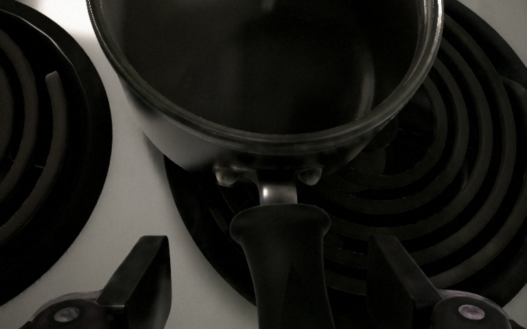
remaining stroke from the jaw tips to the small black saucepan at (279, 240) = 0.024 m
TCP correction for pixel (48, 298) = 0.103 m left, then 0.053 m down
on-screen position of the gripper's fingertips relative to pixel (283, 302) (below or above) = above
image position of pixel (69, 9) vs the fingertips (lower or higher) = higher
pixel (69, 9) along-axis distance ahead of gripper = 0.158 m
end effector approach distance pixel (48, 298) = 0.077 m
